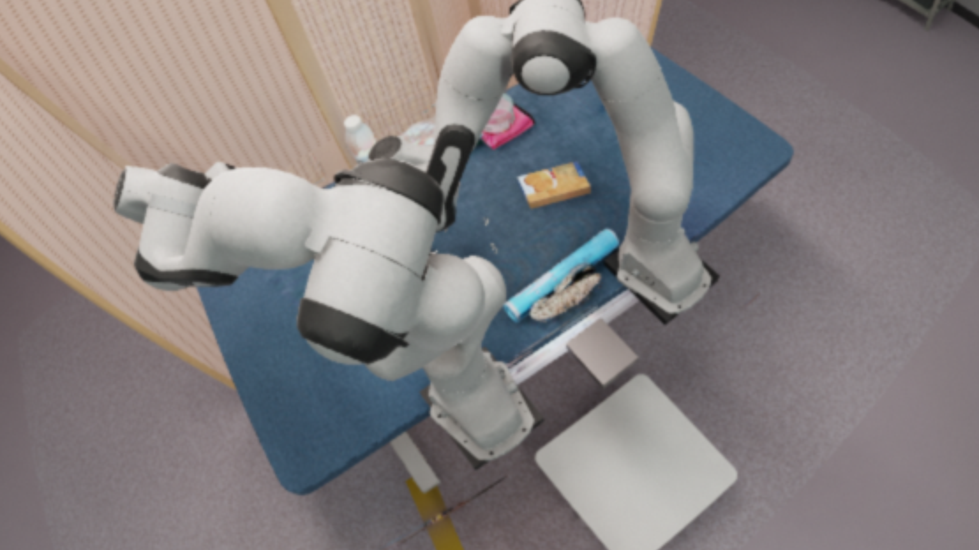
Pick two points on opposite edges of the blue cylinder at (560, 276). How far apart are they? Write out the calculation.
Physical size: about 30.1 cm
Opposite edges: (508, 315), (615, 235)
Size in the image = sqrt((615 - 508)^2 + (315 - 235)^2) = 134 px
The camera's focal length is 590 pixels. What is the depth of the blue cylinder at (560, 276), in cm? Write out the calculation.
Distance = focal length * physical size / size in the image = 590 * 30.1 / 134 = 132.5 cm
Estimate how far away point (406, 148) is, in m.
1.09
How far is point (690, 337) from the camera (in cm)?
198.9
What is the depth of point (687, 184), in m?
0.96
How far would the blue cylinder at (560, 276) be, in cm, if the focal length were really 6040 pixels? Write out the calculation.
Distance = focal length * physical size / size in the image = 6040 * 30.1 / 134 = 1356.7 cm
